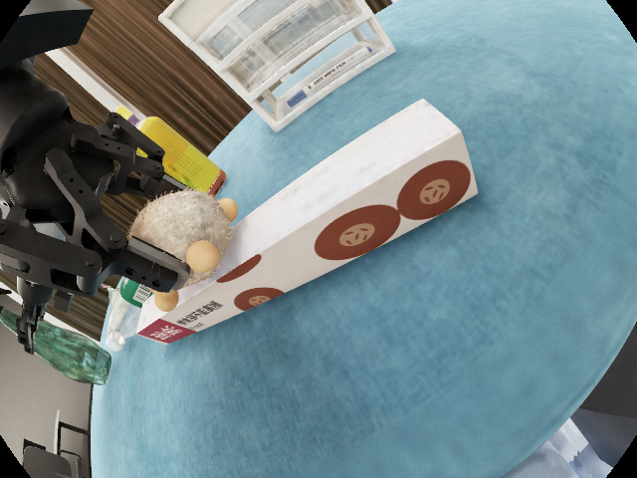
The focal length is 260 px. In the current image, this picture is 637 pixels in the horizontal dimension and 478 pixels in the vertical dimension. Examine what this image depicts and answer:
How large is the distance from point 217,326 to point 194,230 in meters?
0.107

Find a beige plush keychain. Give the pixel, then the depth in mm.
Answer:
(177,223), 124 mm

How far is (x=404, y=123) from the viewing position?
0.118 metres

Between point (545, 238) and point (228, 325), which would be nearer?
point (545, 238)

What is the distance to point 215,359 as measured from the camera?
0.178m

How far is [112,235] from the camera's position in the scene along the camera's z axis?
0.307ft

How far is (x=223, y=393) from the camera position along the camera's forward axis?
154 mm

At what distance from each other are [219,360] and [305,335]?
8.6 centimetres

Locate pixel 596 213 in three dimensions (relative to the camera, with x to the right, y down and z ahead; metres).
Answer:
(0.130, -0.012, 0.069)

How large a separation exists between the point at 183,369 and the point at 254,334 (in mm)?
105

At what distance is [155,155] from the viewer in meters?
0.149

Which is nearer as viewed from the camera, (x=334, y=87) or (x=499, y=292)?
(x=499, y=292)

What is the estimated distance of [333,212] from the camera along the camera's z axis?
121 millimetres

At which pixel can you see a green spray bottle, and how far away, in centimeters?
[89, 367], 28.9 centimeters

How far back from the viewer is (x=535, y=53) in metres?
0.128

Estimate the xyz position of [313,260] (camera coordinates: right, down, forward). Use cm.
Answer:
(-0.3, 1.2, 14.5)

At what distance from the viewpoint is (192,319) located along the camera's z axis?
0.624 ft

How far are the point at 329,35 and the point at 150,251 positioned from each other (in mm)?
323

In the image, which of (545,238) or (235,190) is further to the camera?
(235,190)
